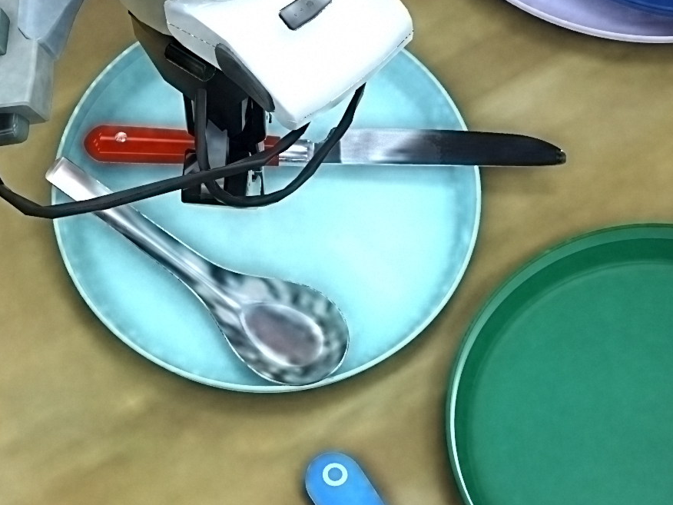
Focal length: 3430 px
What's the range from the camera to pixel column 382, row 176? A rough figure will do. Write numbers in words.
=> One hundred fifty-one centimetres
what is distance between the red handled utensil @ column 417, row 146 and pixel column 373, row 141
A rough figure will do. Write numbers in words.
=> Two centimetres
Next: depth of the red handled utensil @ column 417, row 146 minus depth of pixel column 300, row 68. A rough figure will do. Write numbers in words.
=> Twenty centimetres
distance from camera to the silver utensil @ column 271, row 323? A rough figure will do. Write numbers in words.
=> One hundred forty-seven centimetres
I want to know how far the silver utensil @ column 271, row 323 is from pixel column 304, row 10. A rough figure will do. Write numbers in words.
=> Twenty-two centimetres
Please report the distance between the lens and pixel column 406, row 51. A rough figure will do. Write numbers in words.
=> One hundred fifty-one centimetres
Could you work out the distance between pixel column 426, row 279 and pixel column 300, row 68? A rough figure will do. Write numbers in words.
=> Twenty-two centimetres
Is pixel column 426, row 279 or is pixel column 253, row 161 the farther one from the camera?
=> Pixel column 426, row 279
